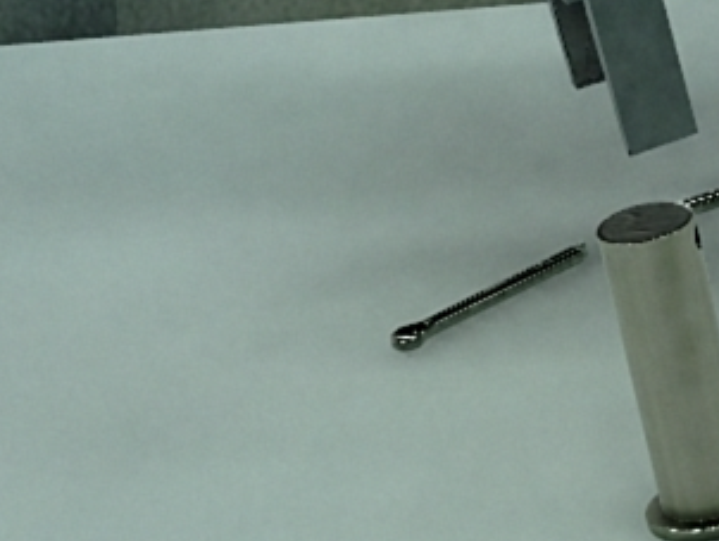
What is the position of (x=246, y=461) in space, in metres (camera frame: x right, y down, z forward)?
(-0.024, 0.041, 1.179)

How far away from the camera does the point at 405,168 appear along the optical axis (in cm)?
131.2

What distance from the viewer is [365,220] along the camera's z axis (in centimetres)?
128.8

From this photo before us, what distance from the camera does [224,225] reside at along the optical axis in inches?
51.40

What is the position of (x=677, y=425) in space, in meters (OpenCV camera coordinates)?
(0.062, 0.030, 1.085)

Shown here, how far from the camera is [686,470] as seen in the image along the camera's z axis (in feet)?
3.57

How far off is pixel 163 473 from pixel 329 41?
0.24 metres

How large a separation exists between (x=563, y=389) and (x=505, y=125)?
0.16 meters

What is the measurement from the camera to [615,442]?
114.5cm

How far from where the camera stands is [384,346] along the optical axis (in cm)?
121.8

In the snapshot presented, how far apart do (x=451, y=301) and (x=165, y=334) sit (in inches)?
2.68

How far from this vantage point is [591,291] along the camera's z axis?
121.9 cm

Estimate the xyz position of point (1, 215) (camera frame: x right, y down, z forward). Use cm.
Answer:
(-8.7, -1.3, 134.5)

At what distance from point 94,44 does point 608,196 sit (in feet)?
0.73

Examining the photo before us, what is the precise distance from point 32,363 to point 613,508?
19.0 cm

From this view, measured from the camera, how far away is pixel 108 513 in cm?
117.1

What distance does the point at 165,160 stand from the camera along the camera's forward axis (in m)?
1.35

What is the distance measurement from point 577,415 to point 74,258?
18.9cm
